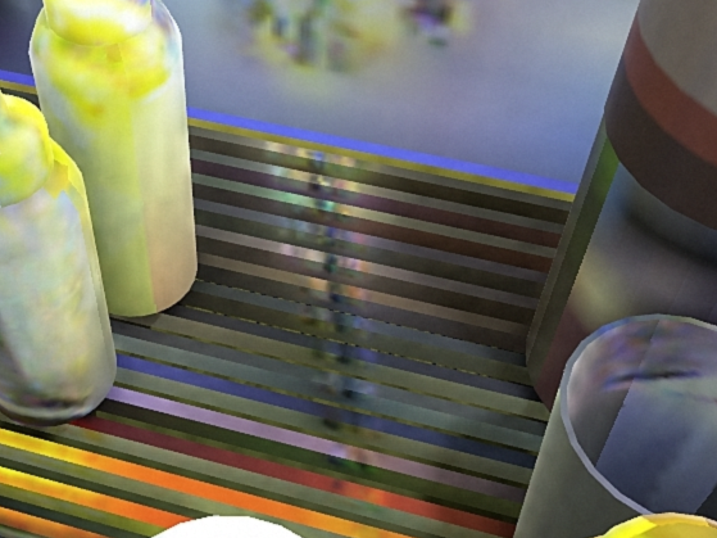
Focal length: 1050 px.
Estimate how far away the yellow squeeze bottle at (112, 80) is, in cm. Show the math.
Physical size ≈ 5.0 cm
Edge pixels: (38, 97), (183, 65)
Size in the image = √((183 - 38)² + (97 - 65)²) = 148 px
Depth = focal length × physical size / size in the image = 1050 × 5.0 / 148 = 35.5 cm
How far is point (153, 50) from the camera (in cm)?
34.4
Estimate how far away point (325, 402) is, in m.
0.431
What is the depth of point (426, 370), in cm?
42.6
